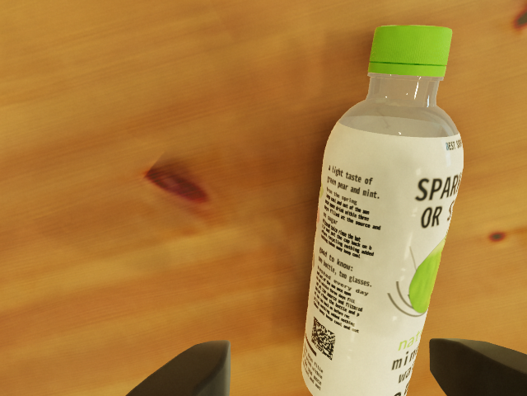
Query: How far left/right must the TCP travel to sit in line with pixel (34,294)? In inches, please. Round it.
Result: 7 in left.
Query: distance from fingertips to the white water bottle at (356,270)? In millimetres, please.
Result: 39 mm.
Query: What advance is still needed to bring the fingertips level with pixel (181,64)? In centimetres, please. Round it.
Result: 3 cm.
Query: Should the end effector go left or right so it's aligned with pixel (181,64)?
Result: Left.
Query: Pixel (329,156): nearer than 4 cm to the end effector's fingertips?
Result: Nope.
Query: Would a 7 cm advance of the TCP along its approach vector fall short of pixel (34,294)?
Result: Yep.
